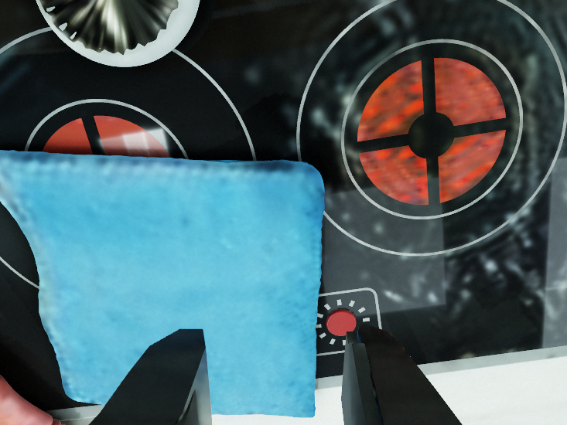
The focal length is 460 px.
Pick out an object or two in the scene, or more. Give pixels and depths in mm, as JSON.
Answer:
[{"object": "blue cloth", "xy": [107, 301], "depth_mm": 174}]

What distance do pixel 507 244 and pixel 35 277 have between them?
180 mm

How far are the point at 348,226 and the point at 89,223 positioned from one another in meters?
0.093

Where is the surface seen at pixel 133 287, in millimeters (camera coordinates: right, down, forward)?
(-56, 28, 171)

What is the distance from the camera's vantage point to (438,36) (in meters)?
0.146

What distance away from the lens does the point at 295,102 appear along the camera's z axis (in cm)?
15.3

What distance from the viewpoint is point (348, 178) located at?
163 millimetres

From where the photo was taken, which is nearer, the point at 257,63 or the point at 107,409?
the point at 107,409

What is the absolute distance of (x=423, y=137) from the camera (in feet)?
0.518

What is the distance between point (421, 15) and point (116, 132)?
0.106 meters

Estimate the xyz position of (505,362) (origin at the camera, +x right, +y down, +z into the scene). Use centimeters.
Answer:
(9.3, 6.3, 19.2)

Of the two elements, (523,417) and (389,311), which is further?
(523,417)

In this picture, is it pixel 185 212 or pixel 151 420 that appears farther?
pixel 185 212

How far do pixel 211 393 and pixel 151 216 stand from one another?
0.262 ft

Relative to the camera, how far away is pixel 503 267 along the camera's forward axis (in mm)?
176

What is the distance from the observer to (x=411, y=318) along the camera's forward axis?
184mm

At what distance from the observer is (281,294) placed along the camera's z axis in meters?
0.173

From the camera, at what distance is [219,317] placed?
0.577ft
